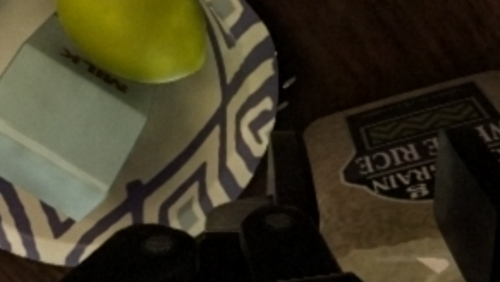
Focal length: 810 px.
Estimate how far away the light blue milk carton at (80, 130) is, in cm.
27.0
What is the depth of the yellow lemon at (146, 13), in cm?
28.7
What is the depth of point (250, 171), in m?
0.320
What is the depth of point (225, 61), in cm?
32.6
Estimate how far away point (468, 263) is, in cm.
15.1
